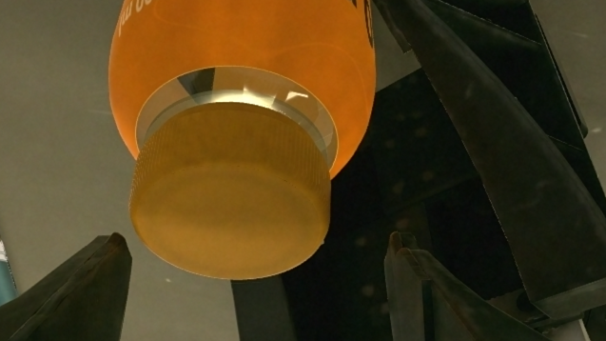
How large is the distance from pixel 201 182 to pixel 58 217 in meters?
0.317

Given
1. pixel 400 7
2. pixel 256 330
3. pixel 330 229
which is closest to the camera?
pixel 400 7

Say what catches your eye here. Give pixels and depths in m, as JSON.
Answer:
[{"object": "orange bottle cap", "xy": [266, 222], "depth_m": 0.132}]

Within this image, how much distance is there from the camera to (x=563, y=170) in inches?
6.34

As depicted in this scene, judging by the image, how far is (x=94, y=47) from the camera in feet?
0.968

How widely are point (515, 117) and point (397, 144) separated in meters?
0.062

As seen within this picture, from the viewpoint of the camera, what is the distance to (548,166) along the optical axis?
162 mm

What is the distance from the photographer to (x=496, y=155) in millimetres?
168

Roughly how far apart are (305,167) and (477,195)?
92mm

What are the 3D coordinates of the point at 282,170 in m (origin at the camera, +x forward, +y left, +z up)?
(0.122, 0.004, 0.000)

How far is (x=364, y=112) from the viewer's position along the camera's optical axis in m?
0.151

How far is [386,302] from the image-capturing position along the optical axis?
0.649 ft

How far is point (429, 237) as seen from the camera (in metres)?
0.199

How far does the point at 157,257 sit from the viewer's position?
435 millimetres

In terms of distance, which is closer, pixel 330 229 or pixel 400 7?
pixel 400 7

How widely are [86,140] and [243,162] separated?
0.818ft

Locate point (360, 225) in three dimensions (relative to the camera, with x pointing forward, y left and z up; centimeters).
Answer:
(22.7, -1.9, -1.8)

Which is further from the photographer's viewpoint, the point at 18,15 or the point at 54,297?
the point at 18,15
